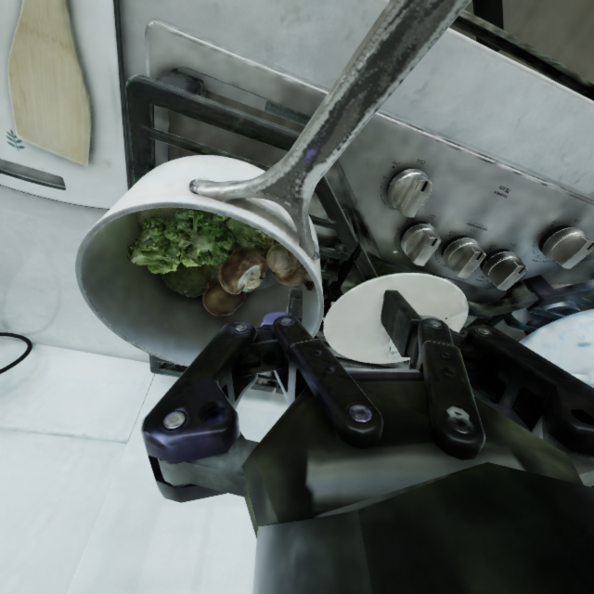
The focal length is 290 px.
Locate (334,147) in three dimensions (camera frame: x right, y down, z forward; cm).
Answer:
(2.0, -8.1, 15.4)

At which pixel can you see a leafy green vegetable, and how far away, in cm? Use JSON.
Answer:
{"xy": [207, 236], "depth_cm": 27.5}

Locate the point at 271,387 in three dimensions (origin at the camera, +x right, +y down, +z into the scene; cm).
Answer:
(-5.2, 18.3, 58.1)

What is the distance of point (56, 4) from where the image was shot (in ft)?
0.71

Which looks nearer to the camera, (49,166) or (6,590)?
(49,166)

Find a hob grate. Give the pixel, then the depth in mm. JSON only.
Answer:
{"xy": [174, 91], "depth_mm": 230}

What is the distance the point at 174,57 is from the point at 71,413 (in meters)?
0.57

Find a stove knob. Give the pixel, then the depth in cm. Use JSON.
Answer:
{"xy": [420, 238], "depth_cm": 33.1}

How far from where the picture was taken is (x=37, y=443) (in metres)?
0.48

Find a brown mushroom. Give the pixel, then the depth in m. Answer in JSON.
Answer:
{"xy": [238, 279], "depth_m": 0.295}

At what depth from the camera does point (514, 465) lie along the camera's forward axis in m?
0.07

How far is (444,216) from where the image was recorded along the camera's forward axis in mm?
341

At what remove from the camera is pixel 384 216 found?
1.114 ft

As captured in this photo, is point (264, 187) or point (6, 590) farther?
point (6, 590)

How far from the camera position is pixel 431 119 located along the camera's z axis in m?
0.28

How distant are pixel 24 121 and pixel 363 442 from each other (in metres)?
0.40

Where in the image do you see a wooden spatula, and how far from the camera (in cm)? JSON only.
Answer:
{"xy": [52, 50], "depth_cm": 23.6}

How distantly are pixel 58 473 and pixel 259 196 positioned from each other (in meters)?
0.58

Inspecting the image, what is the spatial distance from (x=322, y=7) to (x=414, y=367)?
0.28m

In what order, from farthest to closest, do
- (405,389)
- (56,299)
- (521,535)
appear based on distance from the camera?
(56,299) > (405,389) > (521,535)

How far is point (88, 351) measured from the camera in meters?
0.58

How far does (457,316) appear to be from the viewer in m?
0.40
